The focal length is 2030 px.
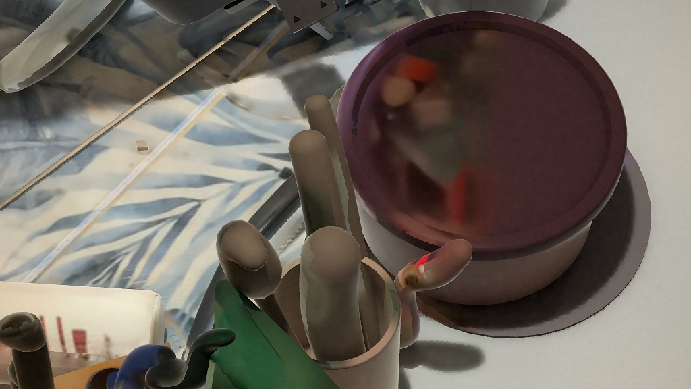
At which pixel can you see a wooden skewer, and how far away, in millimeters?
(218, 46), 1169 millimeters

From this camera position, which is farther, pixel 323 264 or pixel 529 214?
pixel 529 214

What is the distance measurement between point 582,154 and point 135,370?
258 mm

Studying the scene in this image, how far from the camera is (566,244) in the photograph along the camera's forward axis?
3.436 feet

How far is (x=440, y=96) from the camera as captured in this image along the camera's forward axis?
1.057 metres

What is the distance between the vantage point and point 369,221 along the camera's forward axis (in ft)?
3.481

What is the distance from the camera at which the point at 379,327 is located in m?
1.012

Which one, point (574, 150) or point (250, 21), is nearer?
point (574, 150)

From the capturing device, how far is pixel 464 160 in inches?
40.77

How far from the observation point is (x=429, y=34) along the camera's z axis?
1.076 m

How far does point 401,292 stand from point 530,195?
0.084 m

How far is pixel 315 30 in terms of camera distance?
115.8 centimetres

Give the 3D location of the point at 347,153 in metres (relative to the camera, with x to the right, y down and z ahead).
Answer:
(0.001, -0.021, 1.033)

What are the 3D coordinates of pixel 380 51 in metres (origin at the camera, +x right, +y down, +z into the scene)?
(0.018, -0.075, 1.067)

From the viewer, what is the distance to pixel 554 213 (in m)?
1.018

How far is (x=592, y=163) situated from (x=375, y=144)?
0.363 ft

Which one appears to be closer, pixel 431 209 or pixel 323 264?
pixel 323 264

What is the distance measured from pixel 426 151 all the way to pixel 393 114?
28 mm
